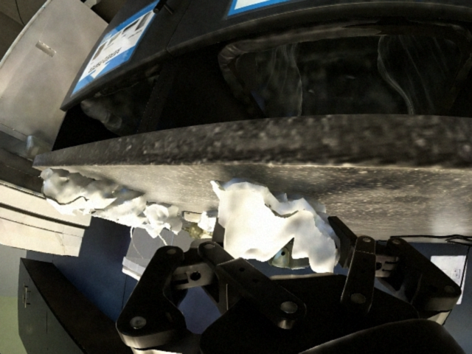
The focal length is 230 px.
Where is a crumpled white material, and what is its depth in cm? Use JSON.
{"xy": [271, 224], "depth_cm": 15.4}
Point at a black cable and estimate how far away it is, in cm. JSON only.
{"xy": [460, 237], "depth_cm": 30.1}
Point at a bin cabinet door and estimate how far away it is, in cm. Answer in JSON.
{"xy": [124, 50], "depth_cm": 36.9}
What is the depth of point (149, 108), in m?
0.288
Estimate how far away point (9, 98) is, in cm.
55.2
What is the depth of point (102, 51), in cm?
46.7
